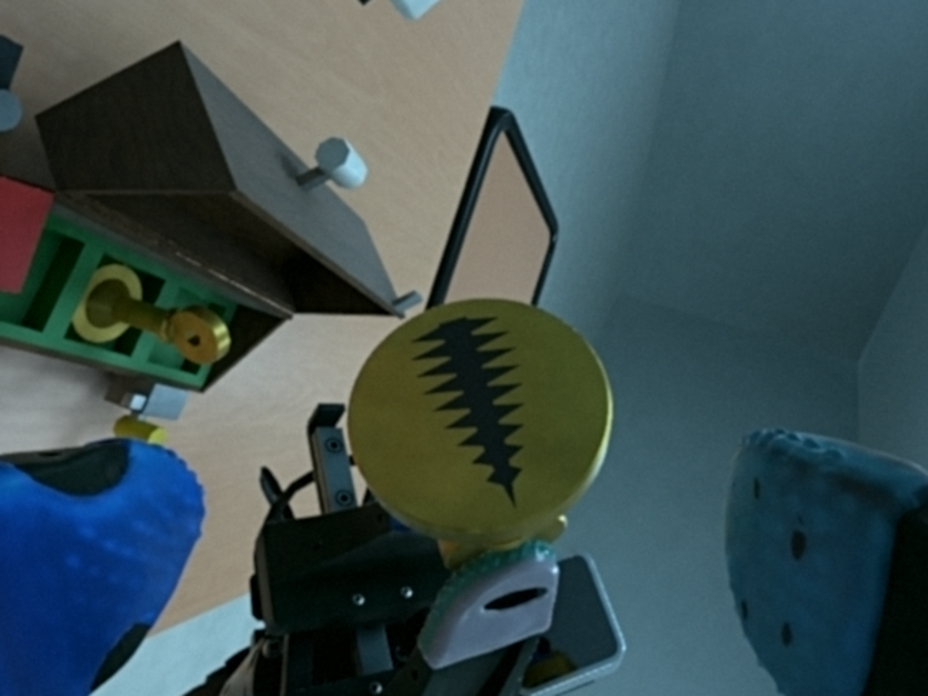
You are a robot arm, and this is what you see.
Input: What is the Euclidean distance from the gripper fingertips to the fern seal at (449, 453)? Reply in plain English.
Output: The fingertips are 13 millimeters from the fern seal at (449, 453).
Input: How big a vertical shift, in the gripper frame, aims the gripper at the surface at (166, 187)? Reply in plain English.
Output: 7 millimeters up in the tool frame.
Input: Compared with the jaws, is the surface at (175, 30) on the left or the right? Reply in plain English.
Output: I'm going with left.
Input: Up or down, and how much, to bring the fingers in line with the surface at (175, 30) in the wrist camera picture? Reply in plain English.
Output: Just 62 millimeters up.
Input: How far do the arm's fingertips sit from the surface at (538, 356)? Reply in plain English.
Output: My estimate: 28 millimeters.
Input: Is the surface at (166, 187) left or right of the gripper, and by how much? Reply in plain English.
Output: 124 millimeters left to line up with the surface at (166, 187).
